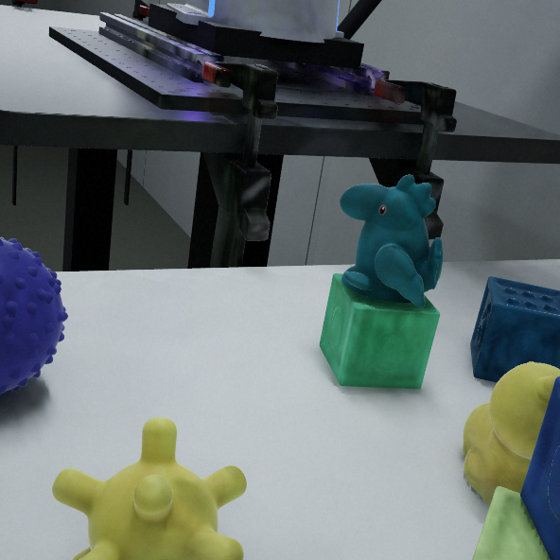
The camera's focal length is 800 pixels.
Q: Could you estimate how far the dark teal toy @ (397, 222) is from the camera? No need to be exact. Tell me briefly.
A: Somewhere near 0.46m.
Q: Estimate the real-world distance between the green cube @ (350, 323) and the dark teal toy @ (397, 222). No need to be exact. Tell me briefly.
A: Estimated: 0.07m.
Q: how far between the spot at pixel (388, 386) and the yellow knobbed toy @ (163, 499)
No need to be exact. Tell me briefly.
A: About 0.25m.
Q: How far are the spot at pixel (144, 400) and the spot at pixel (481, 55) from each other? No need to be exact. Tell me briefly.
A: Best guess: 1.24m.
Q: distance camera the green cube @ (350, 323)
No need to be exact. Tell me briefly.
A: Close to 0.48m.
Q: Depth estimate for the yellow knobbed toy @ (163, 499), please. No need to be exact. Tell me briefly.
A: It's roughly 0.27m from the lens.
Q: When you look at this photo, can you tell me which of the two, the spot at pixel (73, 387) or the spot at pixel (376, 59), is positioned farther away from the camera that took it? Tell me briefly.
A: The spot at pixel (376, 59).
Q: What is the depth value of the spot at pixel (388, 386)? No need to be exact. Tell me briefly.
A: Close to 0.49m.
